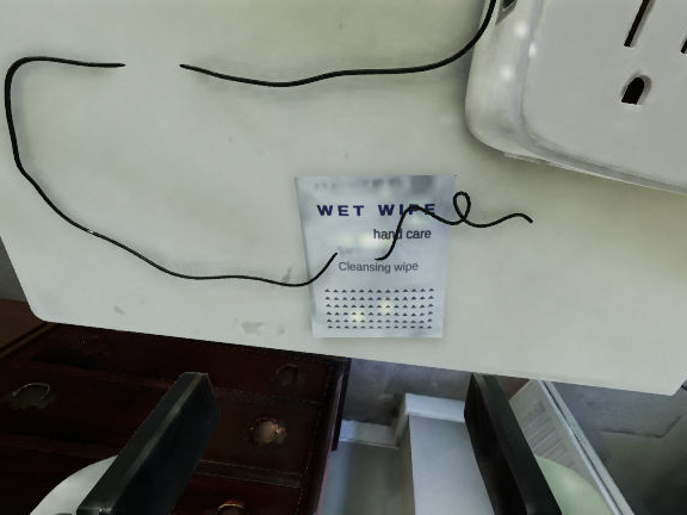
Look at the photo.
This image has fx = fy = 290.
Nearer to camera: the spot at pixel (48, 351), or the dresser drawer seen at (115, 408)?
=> dresser drawer seen at (115, 408)
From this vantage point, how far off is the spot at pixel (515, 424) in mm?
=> 70
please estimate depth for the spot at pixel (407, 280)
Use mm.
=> 131
